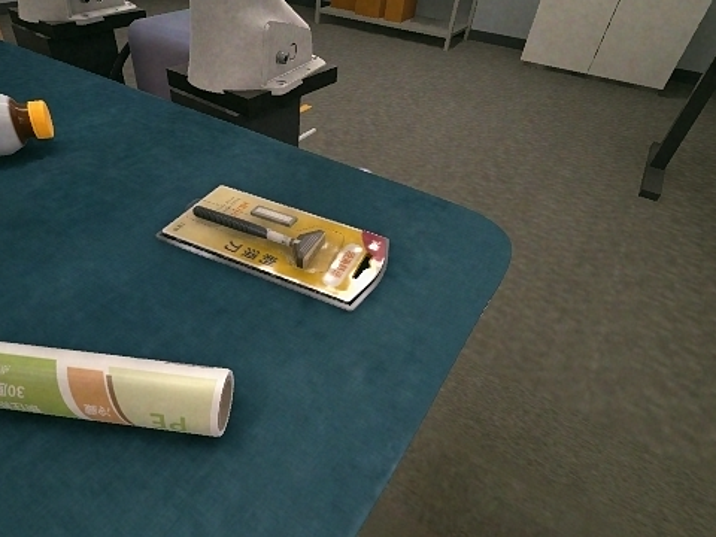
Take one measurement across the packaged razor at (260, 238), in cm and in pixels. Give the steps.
Real size ≈ 18.4 cm
Edge pixels: (185, 213), (381, 278)
Size in pixels = √((381 − 185)² + (278 − 213)²) = 206 px
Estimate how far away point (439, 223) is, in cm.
43.7
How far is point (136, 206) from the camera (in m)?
0.435
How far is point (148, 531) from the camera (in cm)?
22.2
